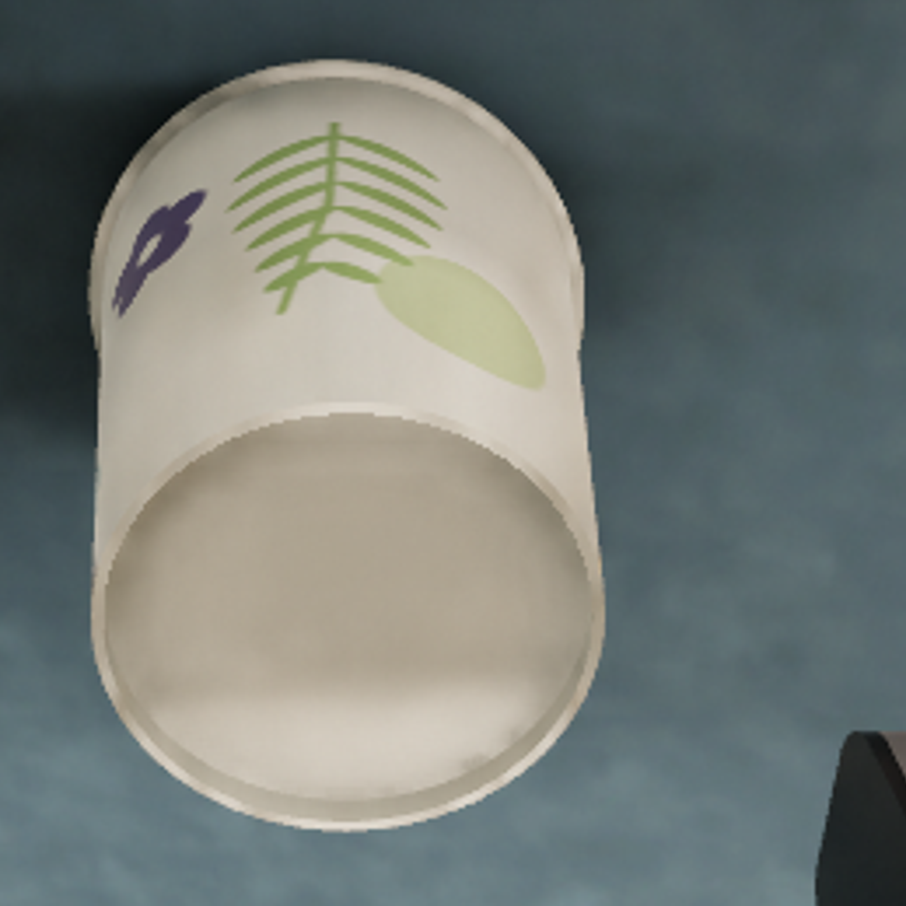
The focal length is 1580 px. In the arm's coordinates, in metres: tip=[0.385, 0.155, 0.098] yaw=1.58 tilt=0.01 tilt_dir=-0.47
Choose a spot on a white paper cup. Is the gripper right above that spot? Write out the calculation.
White paper cup: at (250, 484)
Going straight down, the gripper lands at: (371, 625)
Gap right in the picture ≈ -0.012 m
Gap up in the picture ≈ 0.016 m
Picture right, in the arm's axes = (cos(yaw), sin(yaw)) = (cos(1.58), sin(1.58)) = (-0.009, 1.000)
Picture up, in the arm's axes = (-sin(yaw), cos(yaw)) = (-1.000, -0.009)
Move = gap right × picture right + gap up × picture up = -0.012 × (-0.009, 1.000) + 0.016 × (-1.000, -0.009) = (-0.016, -0.012) m
Goal = tip + move = (0.385, 0.155) + (-0.016, -0.012) = (0.369, 0.143) m
Distance to move = √((-0.016)² + (-0.012)²) = 0.02000 m
Lined up (within 0.02 m)? 0.02000 ≥ 0.02, so no
